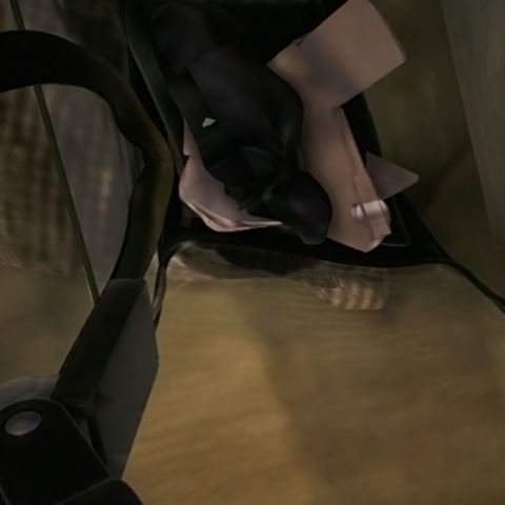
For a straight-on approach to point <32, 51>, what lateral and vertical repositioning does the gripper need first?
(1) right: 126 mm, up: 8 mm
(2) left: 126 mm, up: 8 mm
(2)
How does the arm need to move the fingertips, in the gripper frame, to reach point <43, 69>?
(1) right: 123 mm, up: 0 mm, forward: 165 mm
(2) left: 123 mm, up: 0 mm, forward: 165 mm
(2)
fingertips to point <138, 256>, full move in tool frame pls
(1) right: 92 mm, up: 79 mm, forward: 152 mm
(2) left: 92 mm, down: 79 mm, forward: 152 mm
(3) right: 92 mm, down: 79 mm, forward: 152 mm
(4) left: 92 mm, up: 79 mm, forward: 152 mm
(2)
